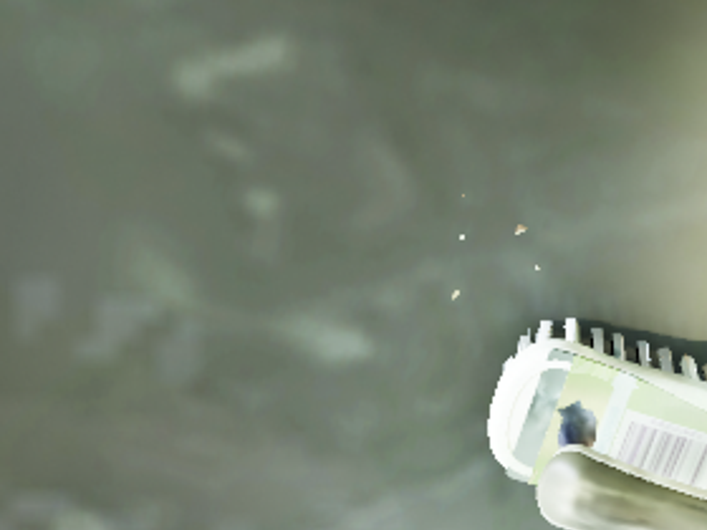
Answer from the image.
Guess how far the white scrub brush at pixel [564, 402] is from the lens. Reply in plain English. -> From the lens, the white scrub brush at pixel [564, 402] is about 33.4 cm away.
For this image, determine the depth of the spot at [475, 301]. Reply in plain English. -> The image puts the spot at [475, 301] at a depth of 35.9 cm.
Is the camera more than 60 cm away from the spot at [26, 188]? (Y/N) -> N
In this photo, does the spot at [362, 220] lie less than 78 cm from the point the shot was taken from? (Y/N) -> Y
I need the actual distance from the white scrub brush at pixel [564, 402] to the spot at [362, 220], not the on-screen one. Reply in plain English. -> In the real scene, the white scrub brush at pixel [564, 402] and the spot at [362, 220] are separated by 7.0 cm, point to point.
